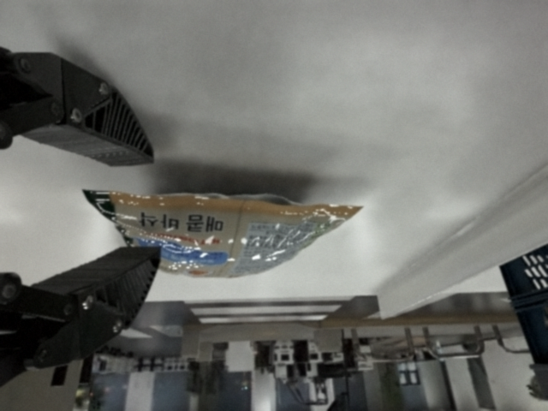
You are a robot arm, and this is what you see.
> What distance separates the white divider strip @ column 507, row 225 from the camera? (in inches) No need to be exact.
11 inches
> How much distance separates the camera from point column 204, row 195? (in inches) No need to be exact.
9 inches
> How far from the camera would you say point column 546, row 259 is? (in inches) No need to be exact.
12 inches
> Which one is farther, camera-wise: point column 24, row 148 or point column 373, row 60?
point column 24, row 148
> Measure how far point column 382, row 71 and the white divider strip @ column 507, row 225 are from each other. (in inches) No need to be exact.
8 inches
> please estimate depth for point column 25, row 12
(in inches) No need to be exact.
5 inches
> Estimate the distance between the camera and point column 382, row 71. (in inches) No need to be exact.
6 inches
